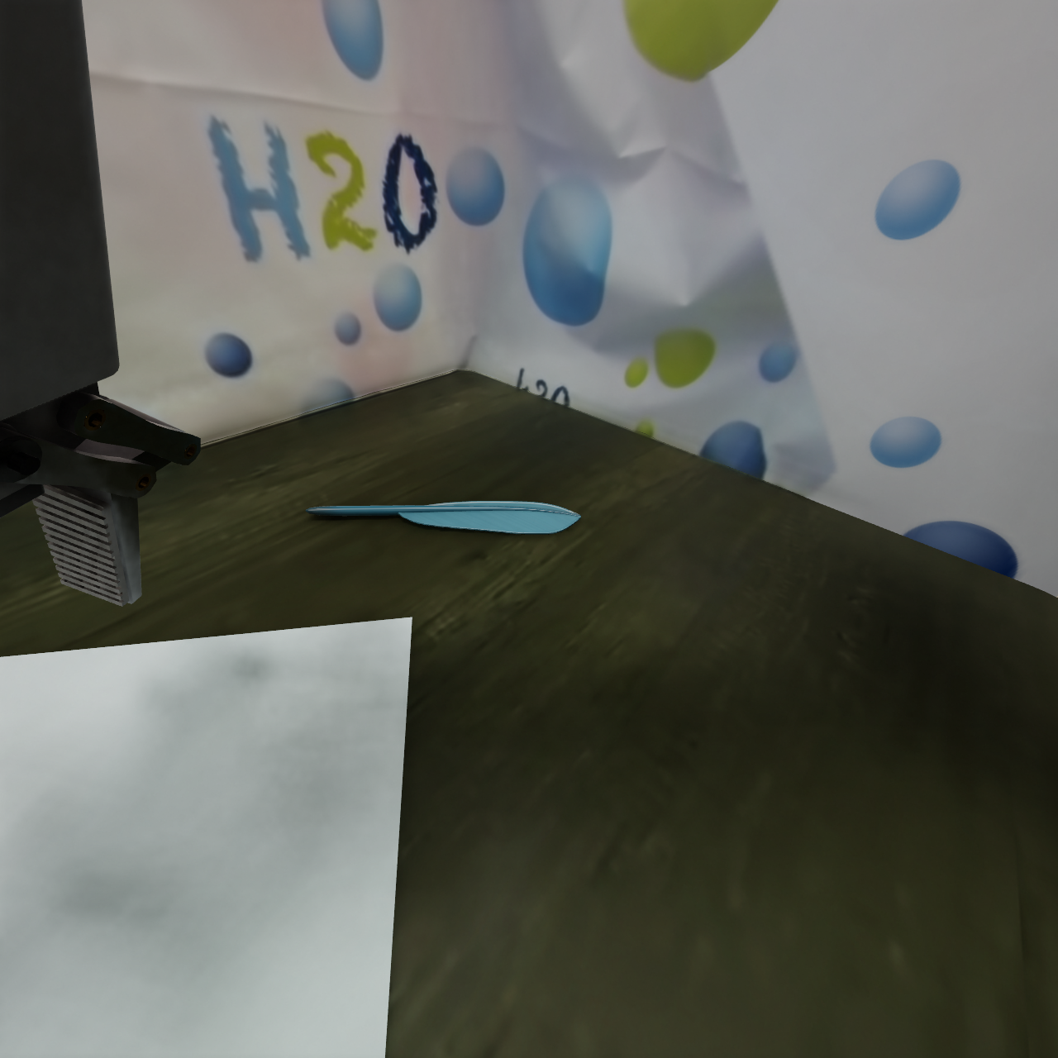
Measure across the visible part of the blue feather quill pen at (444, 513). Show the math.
Actual size ~ 18.9 cm
Opposite edges: (313, 507), (577, 520)
Size in the image = sqrt((577 - 313)**2 + (520 - 507)**2) = 264 px
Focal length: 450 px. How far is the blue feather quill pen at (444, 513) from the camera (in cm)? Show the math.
Distance = focal length * actual size / size in the image = 450 * 18.9 / 264 = 32.2 cm
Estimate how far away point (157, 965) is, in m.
0.141
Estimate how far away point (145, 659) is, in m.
0.225
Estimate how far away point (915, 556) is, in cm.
31.7
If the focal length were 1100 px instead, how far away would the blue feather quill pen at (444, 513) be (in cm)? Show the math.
Distance = focal length * actual size / size in the image = 1100 * 18.9 / 264 = 78.8 cm
